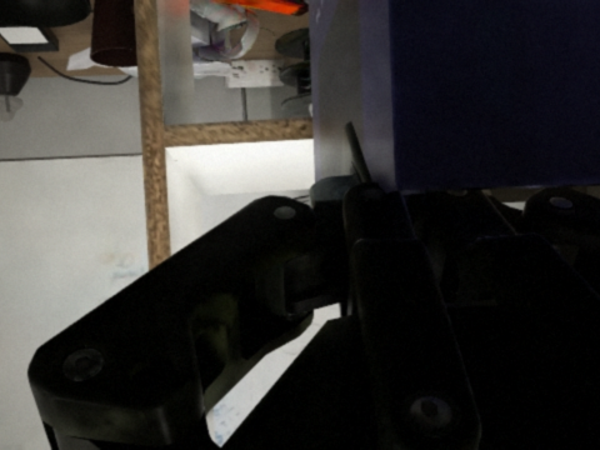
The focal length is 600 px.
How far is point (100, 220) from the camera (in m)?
1.417
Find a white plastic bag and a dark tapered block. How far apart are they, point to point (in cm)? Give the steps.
White plastic bag: pixel (205, 66), depth ≈ 114.0 cm
Dark tapered block: pixel (6, 68), depth ≈ 123.2 cm
Gap across the image ≈ 42.0 cm
Depth gap = 123.2 - 114.0 = 9.2 cm
Distance = √(gap across the image² + depth gap²) = √(42.0² + 9.2²) = 43.0 cm
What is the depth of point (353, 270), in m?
0.097
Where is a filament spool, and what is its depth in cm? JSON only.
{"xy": [288, 48], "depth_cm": 130.8}
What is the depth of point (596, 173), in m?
0.105
